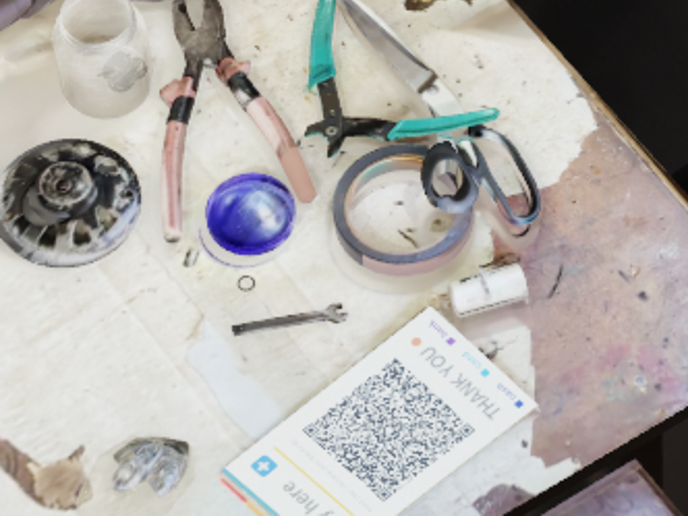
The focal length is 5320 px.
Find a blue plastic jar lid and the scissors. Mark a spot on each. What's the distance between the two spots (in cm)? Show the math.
Blue plastic jar lid: pixel (235, 220), depth: about 440.5 cm
Scissors: pixel (473, 170), depth: about 439.5 cm
Offset in the image plane: about 20.2 cm
Depth offset = 440.5 - 439.5 = 1.0 cm
Distance = sqrt(offset in the image plane^2 + depth offset^2) = sqrt(20.2^2 + 1.0^2) = 20.2 cm
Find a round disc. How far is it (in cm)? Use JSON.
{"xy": [38, 195], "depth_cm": 438.5}
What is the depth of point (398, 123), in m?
4.431
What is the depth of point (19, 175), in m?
4.416
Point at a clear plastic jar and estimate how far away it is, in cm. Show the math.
Position in the image: (104, 38)
Edges: (56, 60), (148, 44)
Span in the image = sqrt((148 - 56)^2 + (60 - 44)^2) = 93 px
Real span: about 7.7 cm
Distance = focal length * real span / span in the image = 5320 * 7.7 / 93 = 440.5 cm
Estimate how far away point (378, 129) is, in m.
4.437
